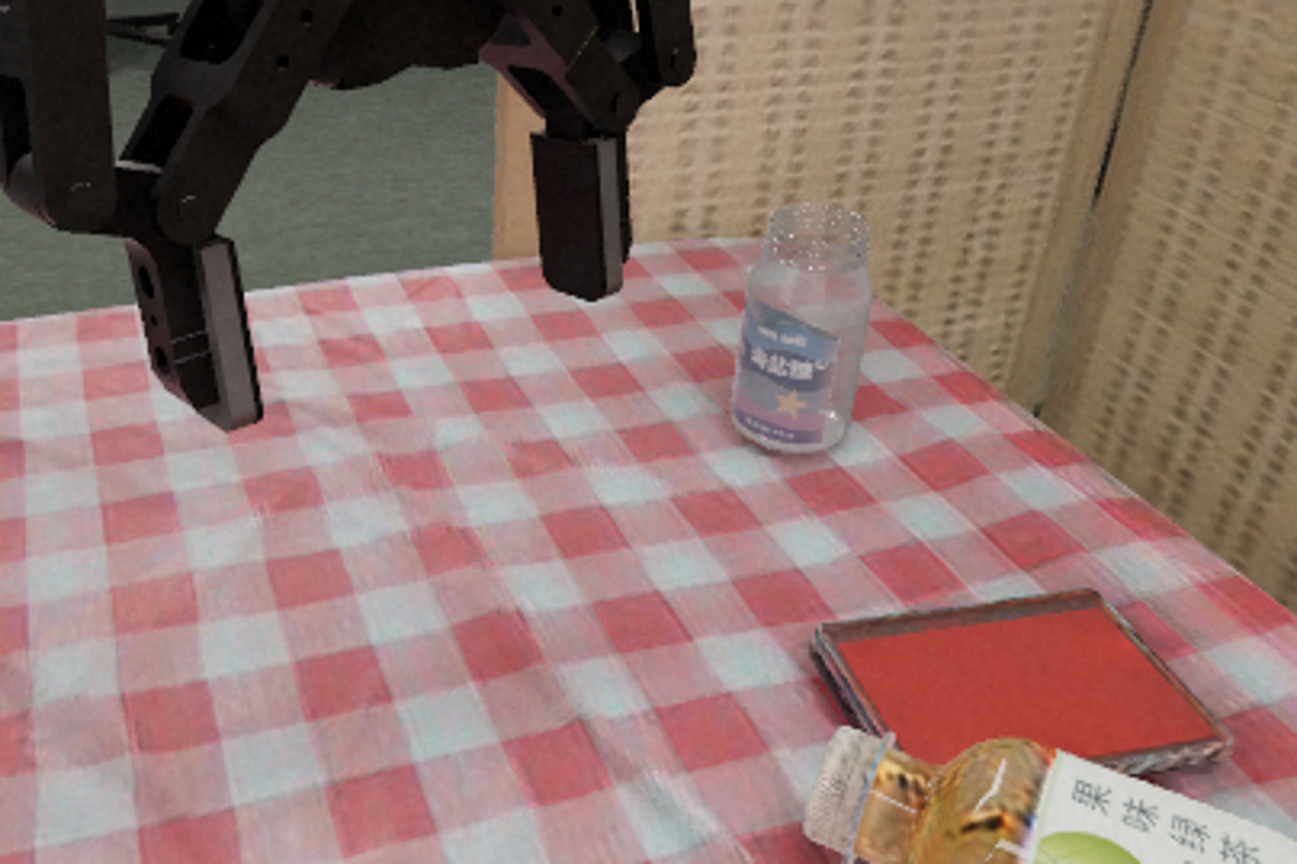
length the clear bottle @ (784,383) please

4.6 inches.

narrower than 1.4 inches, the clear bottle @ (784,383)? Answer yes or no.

No.

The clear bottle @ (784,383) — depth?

23.0 inches.

